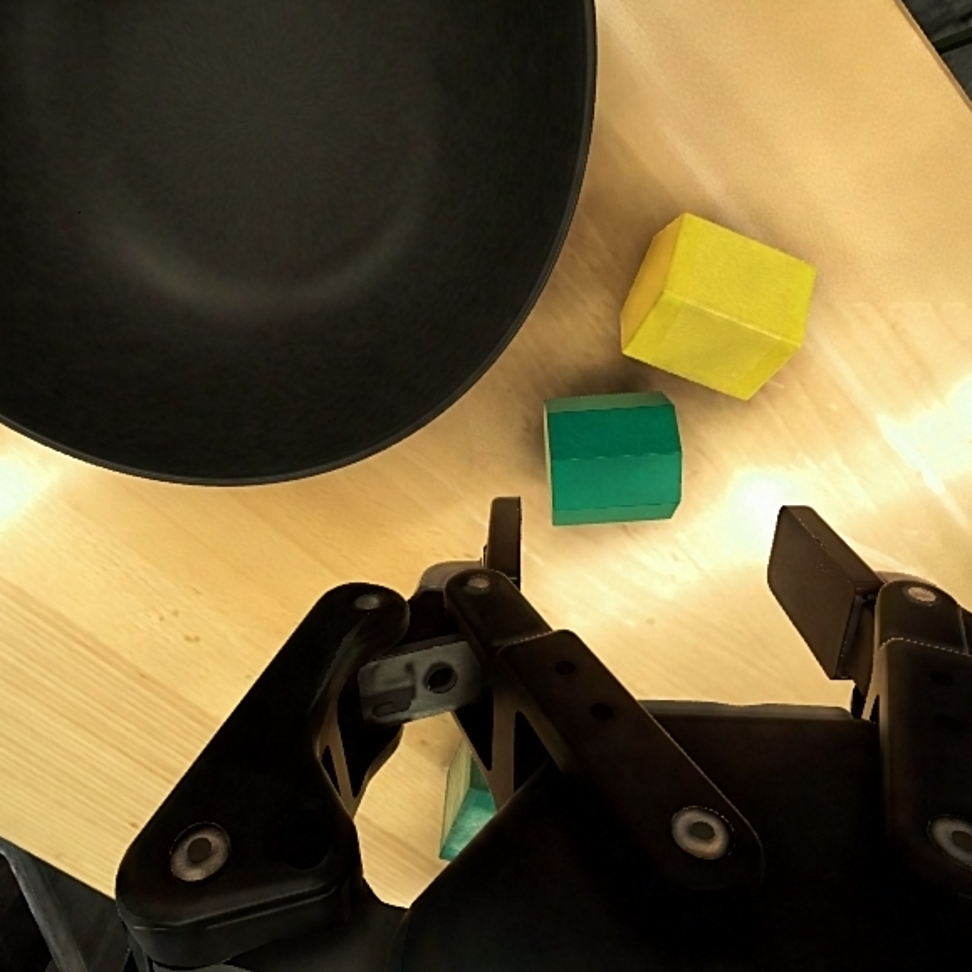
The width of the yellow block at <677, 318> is 5.0cm.
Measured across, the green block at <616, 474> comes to 3.8cm.
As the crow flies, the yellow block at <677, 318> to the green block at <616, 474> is 4.5cm.
